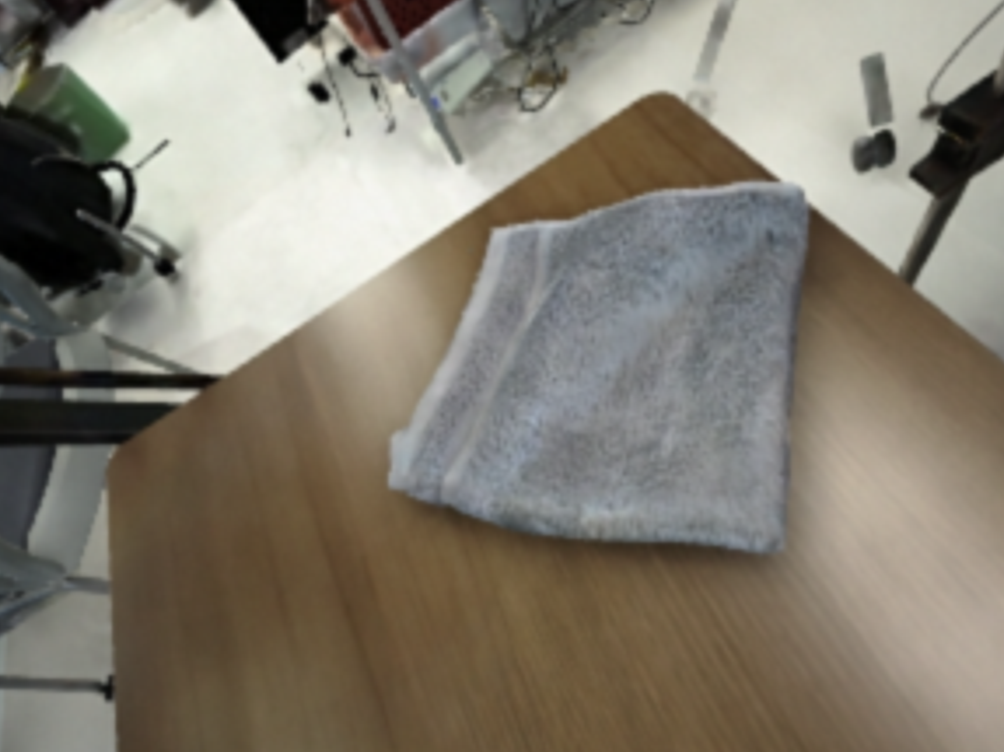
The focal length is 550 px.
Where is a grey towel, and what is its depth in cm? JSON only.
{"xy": [662, 407], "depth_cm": 24.3}
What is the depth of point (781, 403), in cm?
22.3
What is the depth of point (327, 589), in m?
0.284
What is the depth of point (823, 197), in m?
1.049
